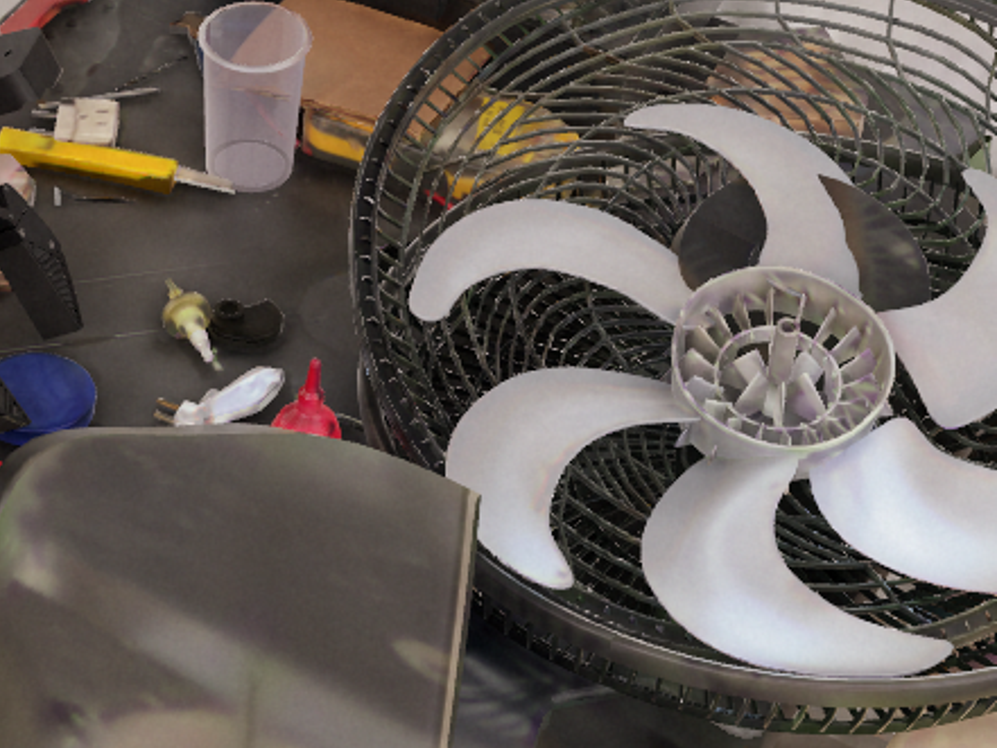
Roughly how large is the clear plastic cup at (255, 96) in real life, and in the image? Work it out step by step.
Actual size ≈ 11.6 cm
Edge pixels: (255, 2), (255, 191)
Size in pixels = 191 - 2 = 189 px
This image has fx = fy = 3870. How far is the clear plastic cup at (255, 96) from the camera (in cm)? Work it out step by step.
Distance = focal length · actual size / size in pixels = 3870 · 11.6 / 189 = 237.5 cm
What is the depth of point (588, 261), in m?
2.152
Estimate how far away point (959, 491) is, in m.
2.070
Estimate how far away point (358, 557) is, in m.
1.833
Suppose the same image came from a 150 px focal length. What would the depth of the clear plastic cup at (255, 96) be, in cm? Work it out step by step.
Distance = focal length · actual size / size in pixels = 150 · 11.6 / 189 = 9.2 cm
